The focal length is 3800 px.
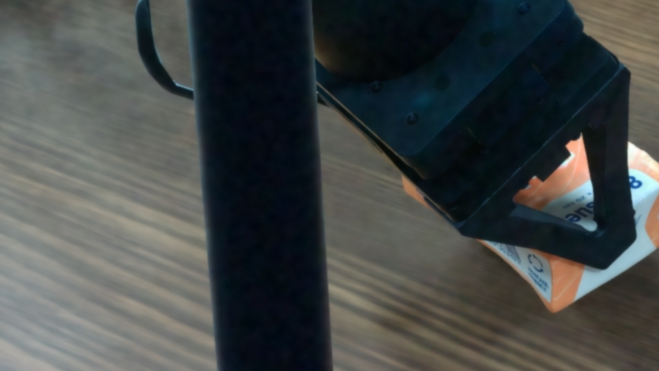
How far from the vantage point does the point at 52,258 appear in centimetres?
122.3

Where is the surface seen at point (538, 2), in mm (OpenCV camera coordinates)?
(59, -52, 1082)

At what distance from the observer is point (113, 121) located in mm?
1273

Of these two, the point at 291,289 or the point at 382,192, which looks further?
the point at 382,192

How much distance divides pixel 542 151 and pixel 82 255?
0.641ft

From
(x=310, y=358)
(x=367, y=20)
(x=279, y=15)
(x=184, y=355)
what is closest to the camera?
(x=279, y=15)

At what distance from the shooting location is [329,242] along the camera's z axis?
1222 millimetres

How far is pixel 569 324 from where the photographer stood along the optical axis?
3.899 ft

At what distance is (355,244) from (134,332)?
3.12 inches

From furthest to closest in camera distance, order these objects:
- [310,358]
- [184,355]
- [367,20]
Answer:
[184,355], [367,20], [310,358]

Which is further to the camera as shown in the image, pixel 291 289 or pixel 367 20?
pixel 367 20

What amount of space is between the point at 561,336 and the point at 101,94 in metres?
0.20

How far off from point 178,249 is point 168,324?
0.04 m

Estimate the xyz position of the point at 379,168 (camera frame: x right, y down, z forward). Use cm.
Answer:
(1.6, -0.6, 124.9)

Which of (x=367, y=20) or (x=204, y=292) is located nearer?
(x=367, y=20)

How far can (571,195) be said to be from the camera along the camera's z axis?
1.16 meters

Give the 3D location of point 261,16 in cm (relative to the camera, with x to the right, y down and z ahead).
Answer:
(-1.3, -3.3, 73.5)

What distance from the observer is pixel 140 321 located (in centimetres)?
119.8

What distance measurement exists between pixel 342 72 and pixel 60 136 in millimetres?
194

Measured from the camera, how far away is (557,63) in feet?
3.60

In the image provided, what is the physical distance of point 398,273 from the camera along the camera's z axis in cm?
121.0

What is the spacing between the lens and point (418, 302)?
119.9 centimetres

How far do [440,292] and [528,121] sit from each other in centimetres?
12.8
